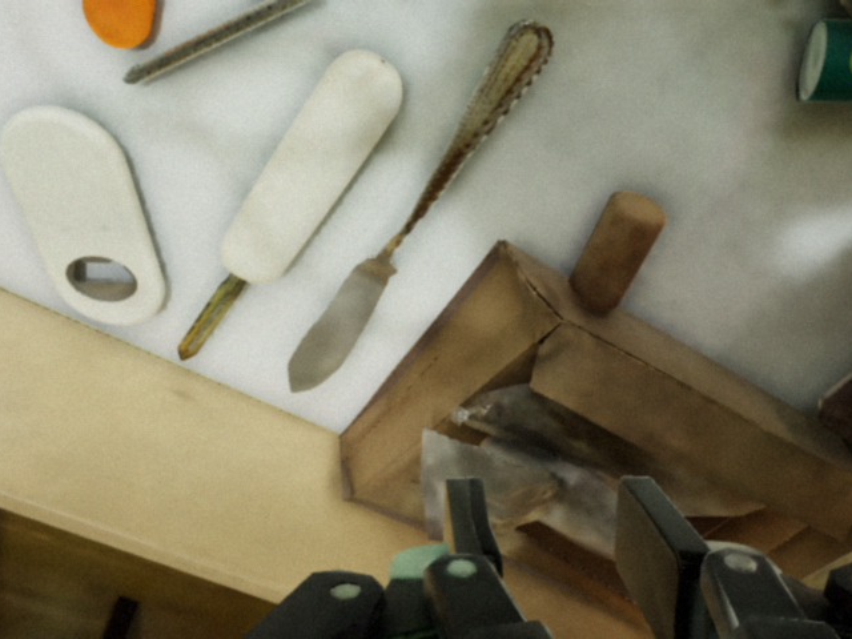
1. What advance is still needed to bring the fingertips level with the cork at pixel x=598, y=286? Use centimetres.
13.5
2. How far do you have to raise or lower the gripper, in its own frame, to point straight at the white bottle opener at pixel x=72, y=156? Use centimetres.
8.5 up
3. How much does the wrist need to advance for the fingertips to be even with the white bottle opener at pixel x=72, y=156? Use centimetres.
14.6
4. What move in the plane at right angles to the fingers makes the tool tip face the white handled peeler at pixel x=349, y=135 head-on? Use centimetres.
4.9 to the left, then 9.1 up
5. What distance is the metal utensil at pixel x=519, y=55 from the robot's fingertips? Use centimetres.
16.6
